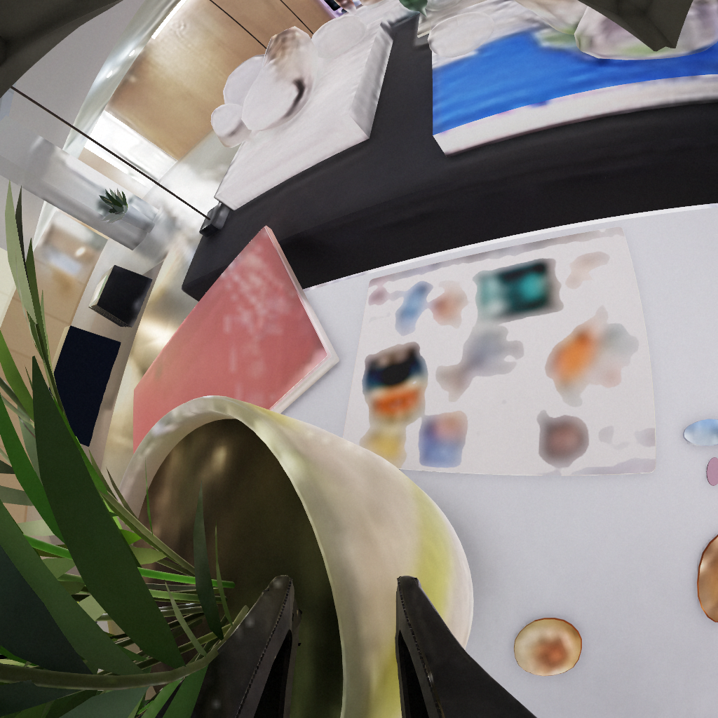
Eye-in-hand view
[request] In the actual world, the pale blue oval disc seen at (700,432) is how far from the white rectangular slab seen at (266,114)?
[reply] About 66.8 centimetres.
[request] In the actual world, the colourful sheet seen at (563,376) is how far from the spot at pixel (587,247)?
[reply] About 9.3 centimetres.
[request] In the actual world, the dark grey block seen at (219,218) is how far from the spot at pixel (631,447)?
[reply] About 74.3 centimetres.
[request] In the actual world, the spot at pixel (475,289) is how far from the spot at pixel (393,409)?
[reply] About 10.4 centimetres.
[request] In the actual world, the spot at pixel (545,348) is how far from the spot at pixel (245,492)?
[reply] About 18.4 centimetres.
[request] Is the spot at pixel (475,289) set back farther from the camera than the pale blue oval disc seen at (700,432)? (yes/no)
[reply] Yes.
